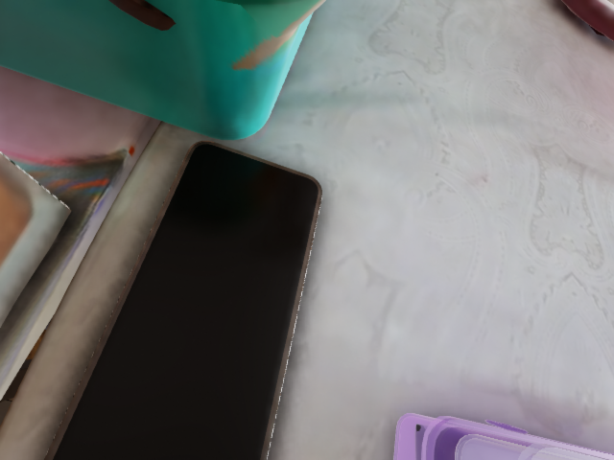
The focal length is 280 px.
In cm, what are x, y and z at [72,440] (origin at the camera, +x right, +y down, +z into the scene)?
(-7.4, 6.7, 8.9)

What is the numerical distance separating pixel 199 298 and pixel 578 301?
242mm

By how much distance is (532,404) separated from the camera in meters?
0.153

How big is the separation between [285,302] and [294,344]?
2.2 cm

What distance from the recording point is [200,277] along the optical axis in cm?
11.6

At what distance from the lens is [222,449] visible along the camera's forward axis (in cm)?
9.9

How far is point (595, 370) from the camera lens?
0.572 feet

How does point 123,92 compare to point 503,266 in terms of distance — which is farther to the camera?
point 503,266

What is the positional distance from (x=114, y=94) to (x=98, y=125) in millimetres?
28

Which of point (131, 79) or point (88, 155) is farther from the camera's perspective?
point (88, 155)

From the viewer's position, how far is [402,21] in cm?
24.3

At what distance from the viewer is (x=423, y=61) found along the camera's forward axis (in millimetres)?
232

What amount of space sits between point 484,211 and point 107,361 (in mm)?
223

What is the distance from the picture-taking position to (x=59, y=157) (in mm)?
140

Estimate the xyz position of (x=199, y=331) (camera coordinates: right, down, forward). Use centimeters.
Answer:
(-4.2, 3.9, 10.9)

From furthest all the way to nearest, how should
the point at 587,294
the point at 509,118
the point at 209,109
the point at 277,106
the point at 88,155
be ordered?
1. the point at 509,118
2. the point at 587,294
3. the point at 277,106
4. the point at 88,155
5. the point at 209,109

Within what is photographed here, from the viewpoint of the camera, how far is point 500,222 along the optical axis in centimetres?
19.5
